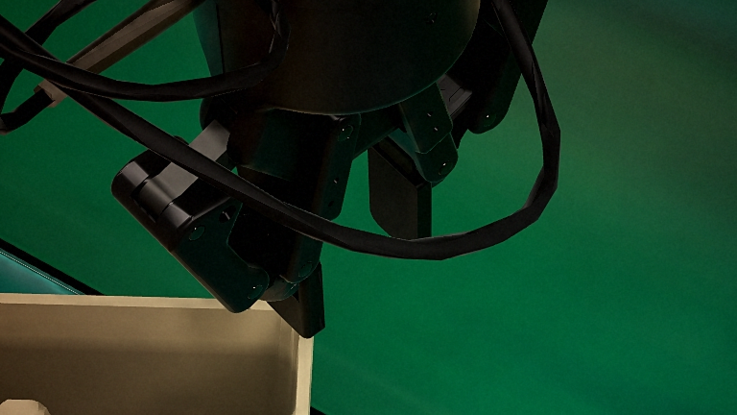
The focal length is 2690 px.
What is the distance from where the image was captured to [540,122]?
710 mm

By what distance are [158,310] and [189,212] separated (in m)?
0.137

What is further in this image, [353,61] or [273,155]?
[273,155]

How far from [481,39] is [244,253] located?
9.1cm

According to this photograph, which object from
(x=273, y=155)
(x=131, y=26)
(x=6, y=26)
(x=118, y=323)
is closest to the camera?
(x=6, y=26)

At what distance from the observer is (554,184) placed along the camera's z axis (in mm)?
695

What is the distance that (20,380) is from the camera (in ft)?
2.815

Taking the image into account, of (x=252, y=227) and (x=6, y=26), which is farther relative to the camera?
(x=252, y=227)

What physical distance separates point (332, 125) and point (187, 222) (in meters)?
0.047

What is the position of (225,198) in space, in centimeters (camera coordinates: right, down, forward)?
(-3.7, -0.2, 70.0)

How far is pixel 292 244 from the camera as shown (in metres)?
0.742

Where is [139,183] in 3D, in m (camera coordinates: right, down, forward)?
(-0.060, -0.006, 0.702)

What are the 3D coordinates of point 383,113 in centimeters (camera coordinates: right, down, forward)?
(0.4, -2.5, 73.3)

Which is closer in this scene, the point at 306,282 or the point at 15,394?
the point at 306,282

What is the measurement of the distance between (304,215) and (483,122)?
0.496 ft

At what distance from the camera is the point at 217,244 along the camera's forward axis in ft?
2.331

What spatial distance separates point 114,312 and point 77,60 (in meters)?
0.199

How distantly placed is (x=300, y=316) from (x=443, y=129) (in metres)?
0.075

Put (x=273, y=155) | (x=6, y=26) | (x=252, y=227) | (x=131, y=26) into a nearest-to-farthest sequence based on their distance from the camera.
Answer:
1. (x=6, y=26)
2. (x=131, y=26)
3. (x=273, y=155)
4. (x=252, y=227)

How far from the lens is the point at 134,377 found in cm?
85.5

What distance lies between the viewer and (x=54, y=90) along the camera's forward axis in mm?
638

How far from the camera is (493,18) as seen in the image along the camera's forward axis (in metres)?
0.738

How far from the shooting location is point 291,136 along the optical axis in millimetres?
706
